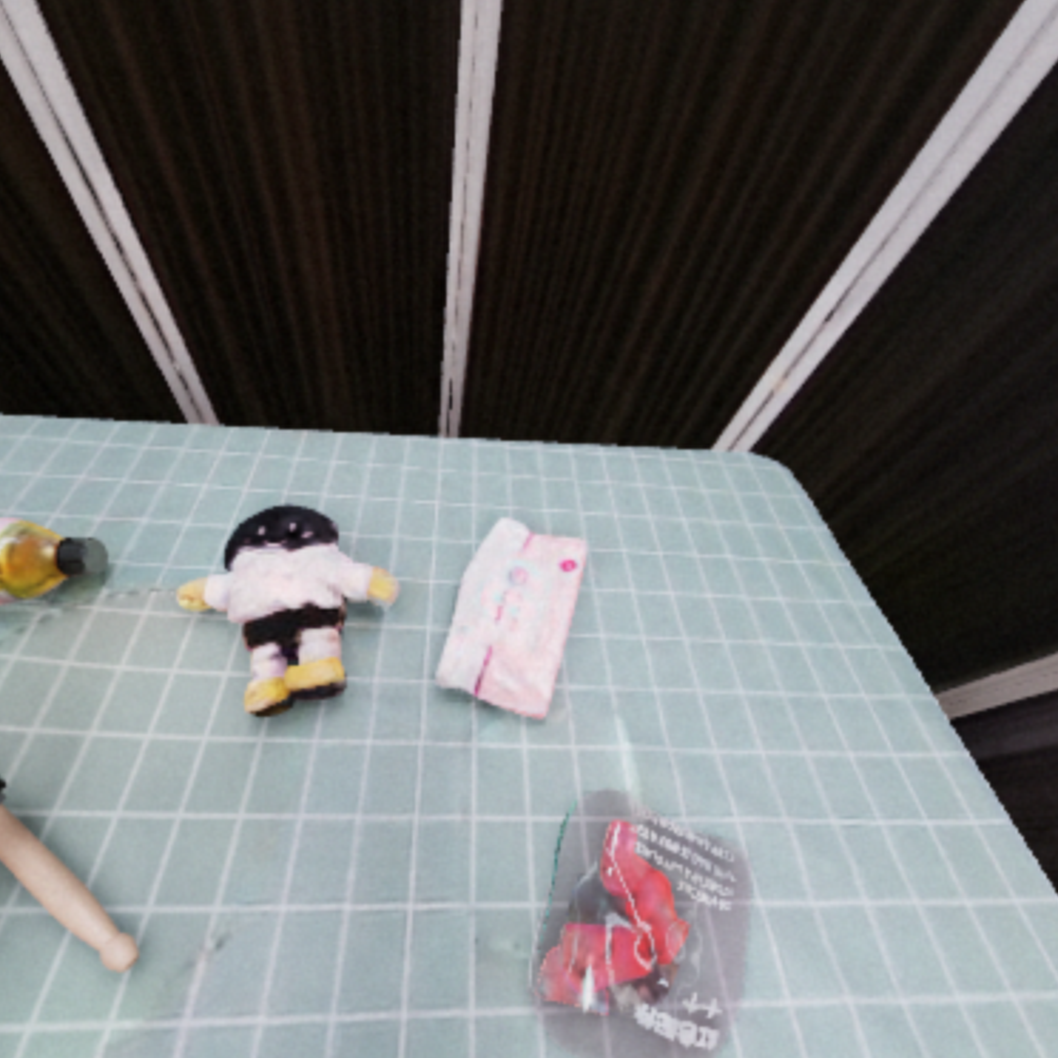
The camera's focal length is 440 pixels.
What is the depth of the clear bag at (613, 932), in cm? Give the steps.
True size ≈ 12.9 cm
Edge pixels: (540, 915), (744, 964)
Size in the image = sqrt((744 - 540)^2 + (964 - 915)^2) = 210 px
Distance from the camera = focal length * true size / size in the image = 440 * 12.9 / 210 = 27.0 cm
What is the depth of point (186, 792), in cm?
29.9
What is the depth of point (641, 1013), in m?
0.243
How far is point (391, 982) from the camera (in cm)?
25.7
